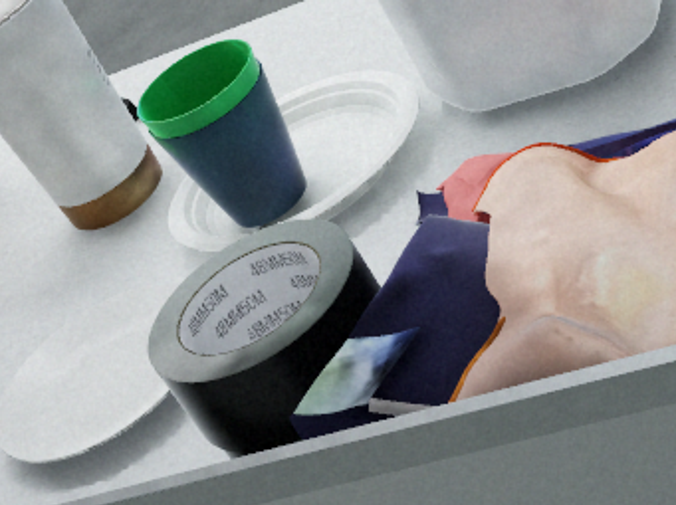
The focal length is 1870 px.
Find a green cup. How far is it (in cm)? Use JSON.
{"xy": [181, 84], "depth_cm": 114.8}
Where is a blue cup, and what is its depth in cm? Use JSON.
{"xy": [256, 189], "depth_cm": 111.9}
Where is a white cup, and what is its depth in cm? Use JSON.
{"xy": [40, 50], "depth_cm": 117.6}
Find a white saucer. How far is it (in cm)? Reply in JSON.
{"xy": [40, 420], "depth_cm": 109.1}
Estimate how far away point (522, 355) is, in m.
0.753
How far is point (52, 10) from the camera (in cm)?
118.2
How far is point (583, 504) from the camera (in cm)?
71.4
